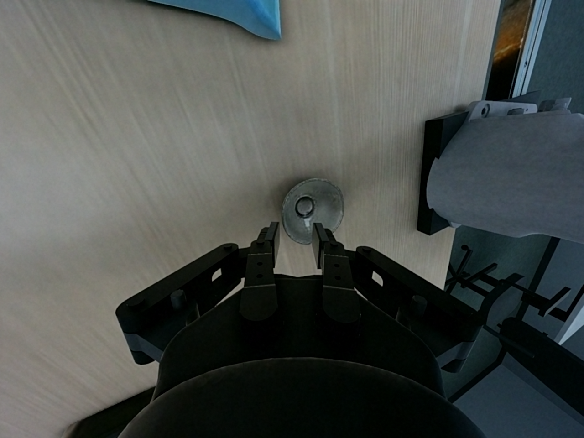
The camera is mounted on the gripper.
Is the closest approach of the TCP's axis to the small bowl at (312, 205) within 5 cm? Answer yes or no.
yes

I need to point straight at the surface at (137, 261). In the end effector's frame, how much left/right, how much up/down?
left 15.5 cm and down 3.5 cm

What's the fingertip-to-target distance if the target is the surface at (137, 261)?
16.0 cm

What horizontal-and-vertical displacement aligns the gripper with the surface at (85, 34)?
left 14.2 cm and up 13.9 cm

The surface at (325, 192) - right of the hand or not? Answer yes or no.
yes

